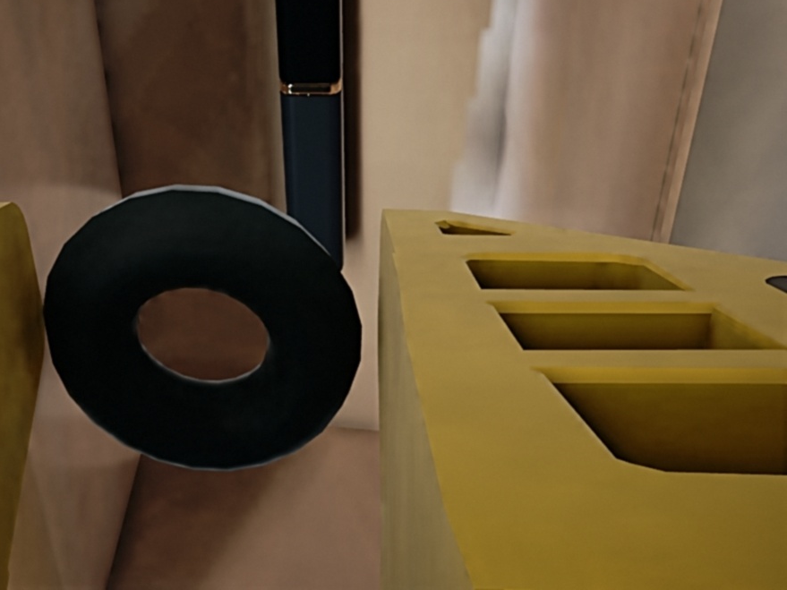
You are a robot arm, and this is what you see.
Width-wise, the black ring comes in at 26 mm.
